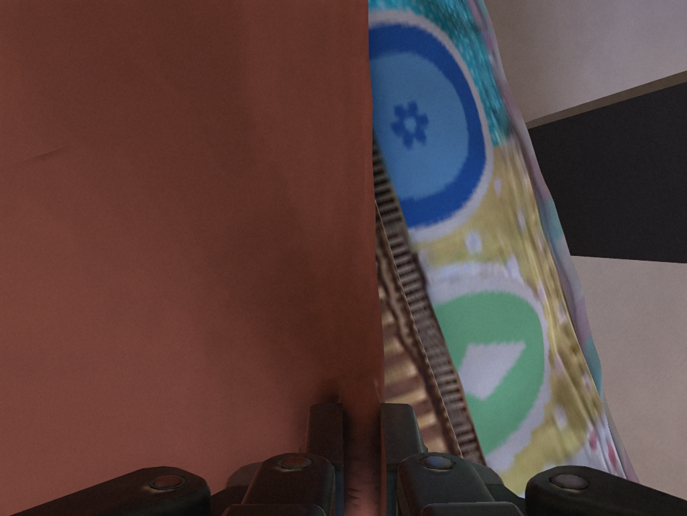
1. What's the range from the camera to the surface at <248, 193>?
16.0 cm
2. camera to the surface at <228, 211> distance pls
15.9 cm
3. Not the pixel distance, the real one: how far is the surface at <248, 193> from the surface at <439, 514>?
9.9 cm
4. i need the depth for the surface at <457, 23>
21.3 cm
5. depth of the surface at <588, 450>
22.3 cm
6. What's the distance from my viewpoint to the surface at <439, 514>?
7.7 cm
